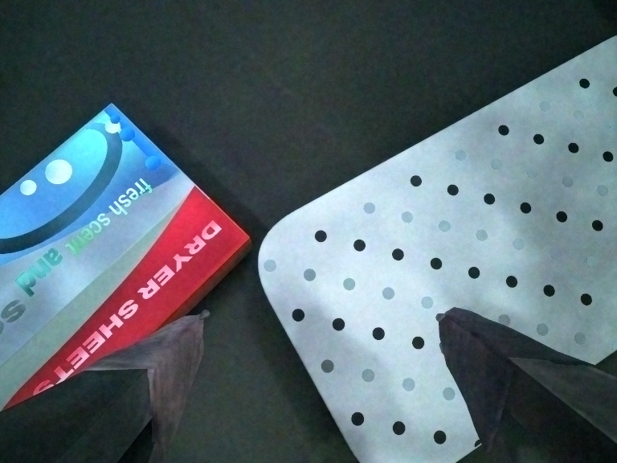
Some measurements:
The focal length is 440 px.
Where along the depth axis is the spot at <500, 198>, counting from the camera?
Roughly 182 millimetres.
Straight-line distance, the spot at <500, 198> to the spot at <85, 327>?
Roughly 171 millimetres.
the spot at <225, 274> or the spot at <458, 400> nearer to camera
The spot at <458, 400>.
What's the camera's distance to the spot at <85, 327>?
Roughly 159 millimetres.
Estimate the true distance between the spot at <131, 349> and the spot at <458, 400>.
Roughly 130 millimetres.
